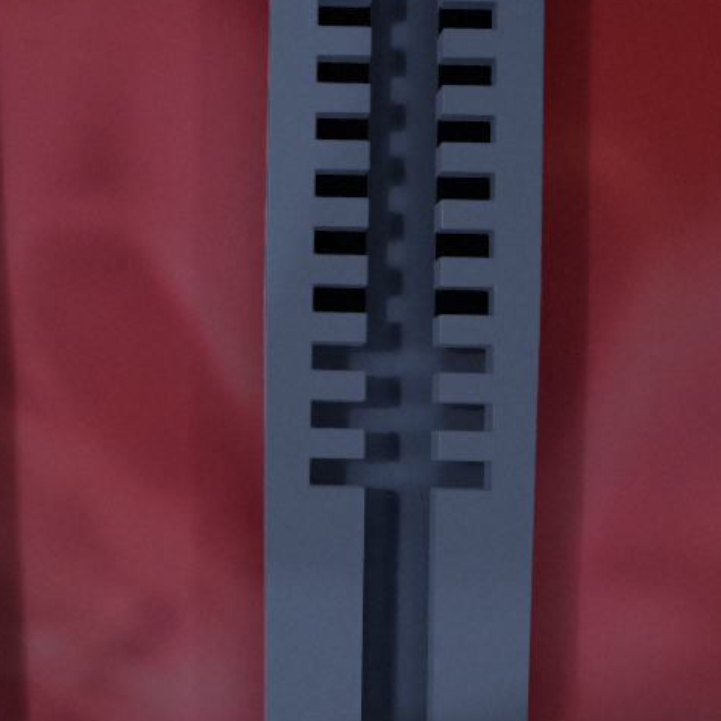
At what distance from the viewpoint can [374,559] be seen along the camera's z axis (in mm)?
138

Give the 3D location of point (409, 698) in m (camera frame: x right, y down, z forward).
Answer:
(0.004, 0.030, 0.138)

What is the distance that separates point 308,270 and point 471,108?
20mm

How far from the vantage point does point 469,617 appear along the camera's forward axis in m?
0.13

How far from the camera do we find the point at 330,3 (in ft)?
0.45

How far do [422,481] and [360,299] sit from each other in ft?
0.06

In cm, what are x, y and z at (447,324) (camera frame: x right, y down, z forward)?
(0.7, -0.3, 13.3)

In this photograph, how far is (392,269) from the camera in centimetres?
14.0

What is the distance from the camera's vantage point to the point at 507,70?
0.443 ft

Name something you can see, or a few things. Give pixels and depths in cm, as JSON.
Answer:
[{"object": "light gray utility knife", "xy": [407, 17], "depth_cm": 14.1}]

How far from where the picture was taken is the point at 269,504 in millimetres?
131

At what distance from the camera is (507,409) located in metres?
0.13

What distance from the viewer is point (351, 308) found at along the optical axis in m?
0.14
